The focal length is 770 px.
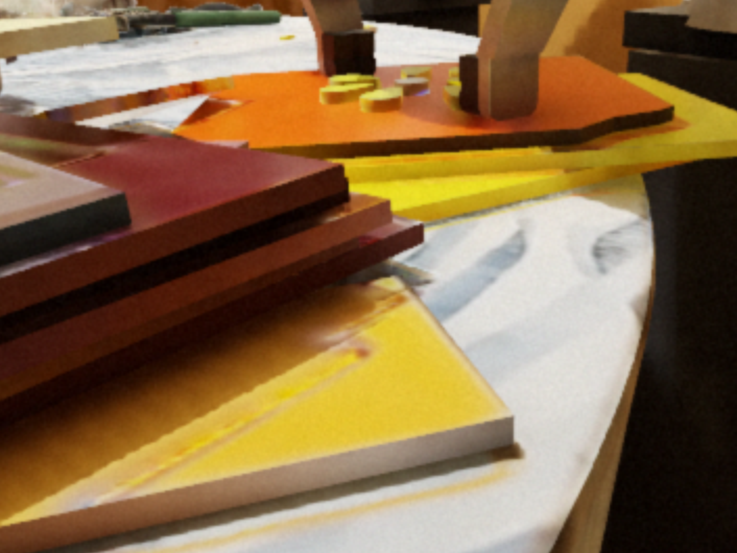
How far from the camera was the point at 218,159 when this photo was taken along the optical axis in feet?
0.437

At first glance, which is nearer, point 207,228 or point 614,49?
point 207,228

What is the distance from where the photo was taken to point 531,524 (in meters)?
0.088

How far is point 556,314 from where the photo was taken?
5.31 inches

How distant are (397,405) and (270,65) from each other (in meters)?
0.364

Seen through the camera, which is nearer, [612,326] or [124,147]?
[612,326]

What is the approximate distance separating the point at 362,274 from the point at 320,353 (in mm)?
42

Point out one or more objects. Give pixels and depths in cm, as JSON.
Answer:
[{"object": "lemon yellow tile", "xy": [698, 134], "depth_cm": 20.6}, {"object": "cream tile", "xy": [26, 36], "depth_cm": 14.0}, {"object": "yellow-orange tile", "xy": [113, 458], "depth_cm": 9.6}]

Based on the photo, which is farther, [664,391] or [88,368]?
[664,391]

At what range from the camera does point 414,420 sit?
9.9 cm

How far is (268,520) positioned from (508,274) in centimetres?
7.8

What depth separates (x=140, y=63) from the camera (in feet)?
1.542

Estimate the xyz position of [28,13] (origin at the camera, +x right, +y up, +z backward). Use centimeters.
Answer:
(-30.7, 23.8, -69.6)

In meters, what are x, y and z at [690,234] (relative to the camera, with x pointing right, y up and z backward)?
(0.179, 0.023, -0.421)

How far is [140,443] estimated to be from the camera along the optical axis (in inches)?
3.87

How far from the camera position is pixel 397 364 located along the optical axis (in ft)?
0.368

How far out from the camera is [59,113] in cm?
19.9

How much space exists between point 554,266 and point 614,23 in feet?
3.366
